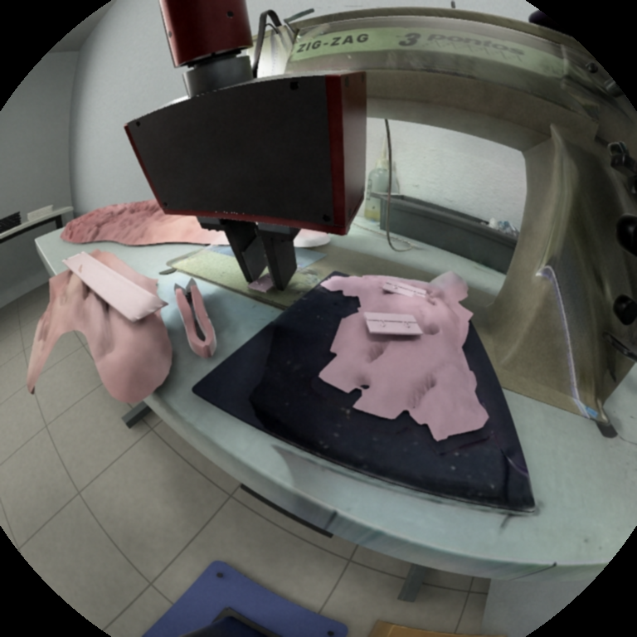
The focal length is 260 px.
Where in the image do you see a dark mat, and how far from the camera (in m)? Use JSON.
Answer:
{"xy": [289, 413], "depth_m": 0.112}

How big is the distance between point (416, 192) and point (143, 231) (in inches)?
21.84

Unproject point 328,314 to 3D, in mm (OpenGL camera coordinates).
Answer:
(7, 3, -186)

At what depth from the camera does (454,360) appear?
0.140 metres

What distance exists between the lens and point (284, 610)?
36.3cm

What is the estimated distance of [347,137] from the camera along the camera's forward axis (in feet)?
0.308

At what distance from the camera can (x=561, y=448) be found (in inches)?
3.68

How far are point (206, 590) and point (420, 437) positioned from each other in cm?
79.8

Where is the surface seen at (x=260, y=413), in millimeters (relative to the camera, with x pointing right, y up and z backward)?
(-26, -42, -110)

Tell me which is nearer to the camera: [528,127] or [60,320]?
[528,127]

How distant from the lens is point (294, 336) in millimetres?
161

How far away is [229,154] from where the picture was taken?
0.369 ft

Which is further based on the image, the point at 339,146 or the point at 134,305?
the point at 134,305

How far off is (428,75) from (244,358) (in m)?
0.212

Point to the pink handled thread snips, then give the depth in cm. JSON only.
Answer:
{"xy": [181, 295], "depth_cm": 17.9}

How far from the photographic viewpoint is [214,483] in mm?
694

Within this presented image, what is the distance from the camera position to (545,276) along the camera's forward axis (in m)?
0.125

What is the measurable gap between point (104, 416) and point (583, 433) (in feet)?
4.375

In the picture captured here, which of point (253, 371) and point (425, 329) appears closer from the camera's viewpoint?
point (253, 371)
